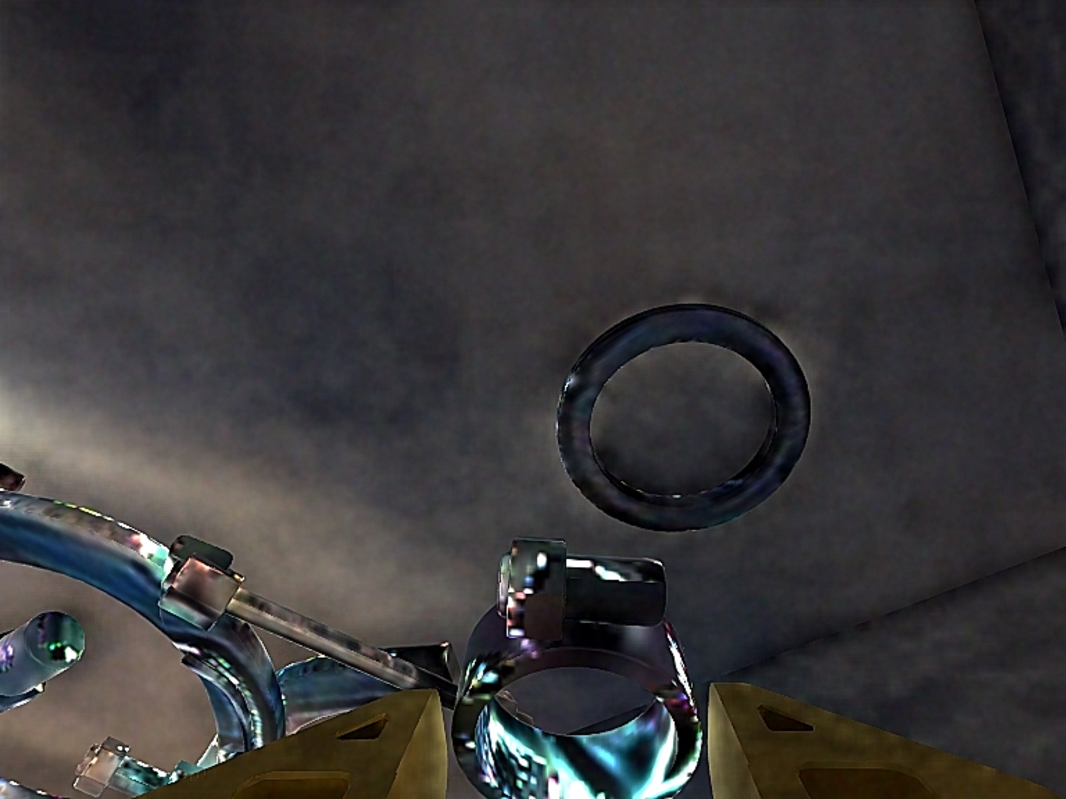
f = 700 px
The real-world width of the black ring is close to 4.6 cm.
Comparing the chrome seat collar with the axle bolt, the object at greater depth is the axle bolt.
